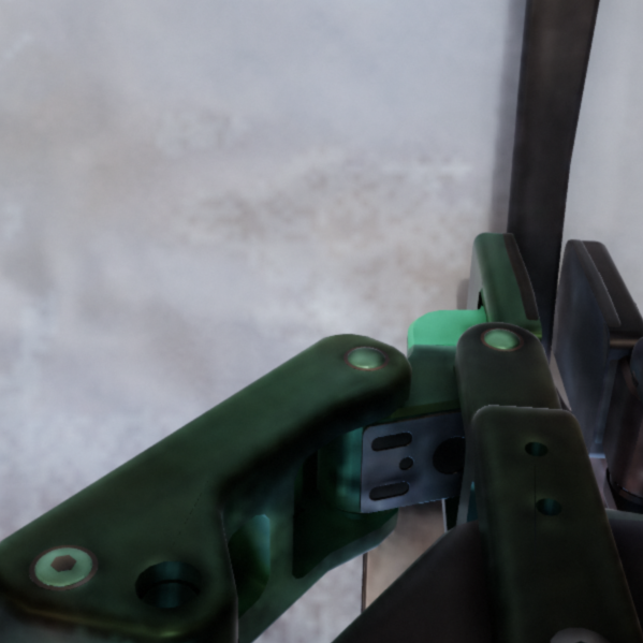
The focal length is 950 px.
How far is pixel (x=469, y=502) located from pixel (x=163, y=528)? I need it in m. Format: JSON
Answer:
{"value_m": 0.034}
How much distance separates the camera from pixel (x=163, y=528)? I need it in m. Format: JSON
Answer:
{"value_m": 0.092}
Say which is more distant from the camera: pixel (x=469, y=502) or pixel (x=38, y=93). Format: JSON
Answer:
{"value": "pixel (x=38, y=93)"}
